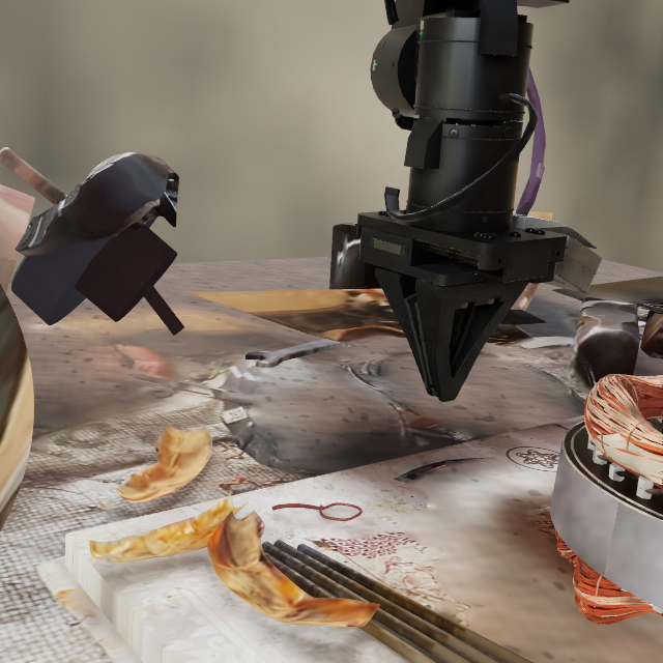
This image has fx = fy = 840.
[request] Tell me the distance from the camera to the thin dark grey rods at pixel 381,617. Report lengths in mm.
[reply] 293 mm.
[request] Is the separation between the long yellow-orange strip at pixel 146,548 and the camera under 520 mm?
[reply] Yes.
[request] Estimate the distance that separates the curved orange strip at pixel 159,481 and the long yellow-orange strip at pixel 146,548. Report lengths in mm.
[reply] 91 mm.
[request] Estimate the distance from the camera to the curved orange strip at pixel 159,481. Report lengths in mm.
[reply] 413 mm.
[request] What depth does the camera see the open-end wrench at pixel 274,356 at, in mm?
[reply] 630 mm.
[request] Measured from the camera, is point 496,152 farther than point 585,260?
[reply] No.
